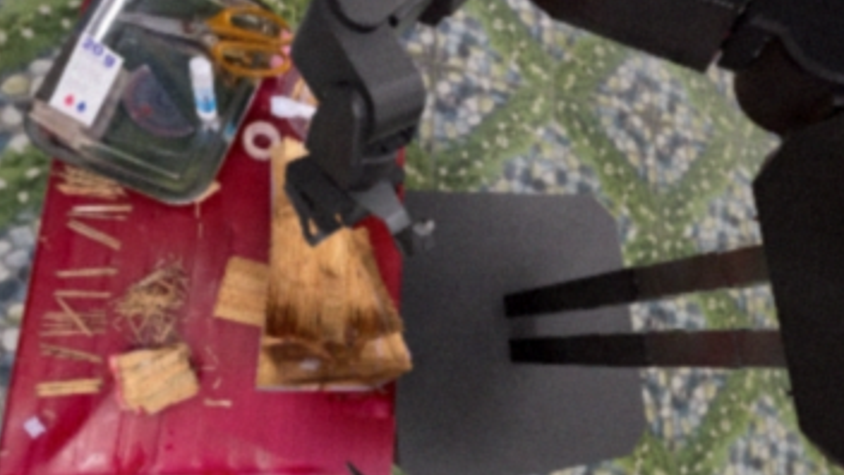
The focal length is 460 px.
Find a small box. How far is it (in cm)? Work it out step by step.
Pixel: (87, 97)
Endpoints: (50, 129), (107, 49)
Size in the image = √((107 − 50)² + (129 − 49)²) = 98 px
Physical size ≈ 11.5 cm
Distance = focal length × physical size ÷ size in the image = 460 × 11.5 ÷ 98 = 54.0 cm
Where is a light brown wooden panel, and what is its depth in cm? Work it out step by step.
Pixel: (240, 277)
Endpoints: (236, 321), (250, 259)
Size in the image = √((250 − 236)² + (321 − 259)²) = 64 px
Physical size ≈ 8.0 cm
Distance = focal length × physical size ÷ size in the image = 460 × 8.0 ÷ 64 = 57.5 cm
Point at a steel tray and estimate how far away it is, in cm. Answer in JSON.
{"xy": [181, 169], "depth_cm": 57.7}
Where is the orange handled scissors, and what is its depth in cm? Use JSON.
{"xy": [173, 27], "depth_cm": 59.0}
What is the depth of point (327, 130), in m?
0.363
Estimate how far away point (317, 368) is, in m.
0.591
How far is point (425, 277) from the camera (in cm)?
93.9
